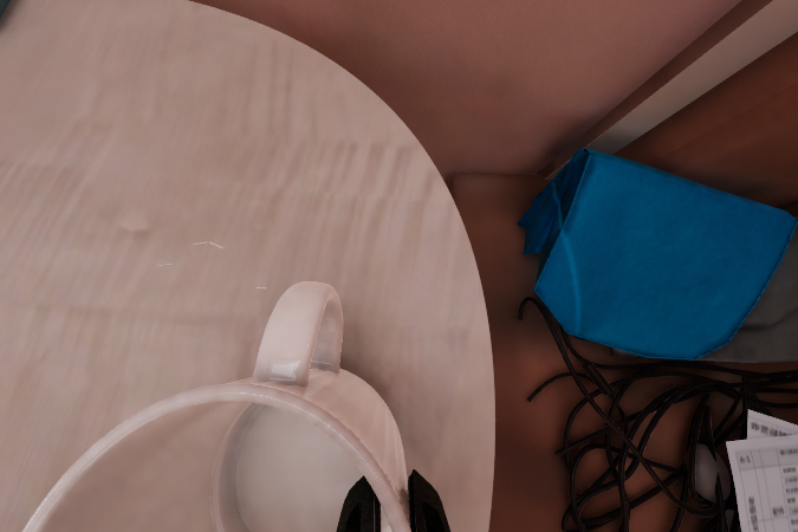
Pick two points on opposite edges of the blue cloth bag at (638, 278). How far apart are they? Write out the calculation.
True size ≈ 23.9 cm
Edges: (616, 348), (673, 174)
Size in the image = √((673 - 616)² + (348 - 174)²) = 183 px
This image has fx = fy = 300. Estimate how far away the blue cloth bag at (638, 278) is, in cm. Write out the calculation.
Depth = focal length · true size / size in the image = 300 · 23.9 / 183 = 39.2 cm
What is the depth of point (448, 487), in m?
0.158
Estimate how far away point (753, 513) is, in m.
0.340
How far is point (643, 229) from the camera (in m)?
0.383
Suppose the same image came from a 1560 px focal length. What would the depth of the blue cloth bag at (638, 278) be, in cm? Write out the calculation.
Depth = focal length · true size / size in the image = 1560 · 23.9 / 183 = 203.7 cm
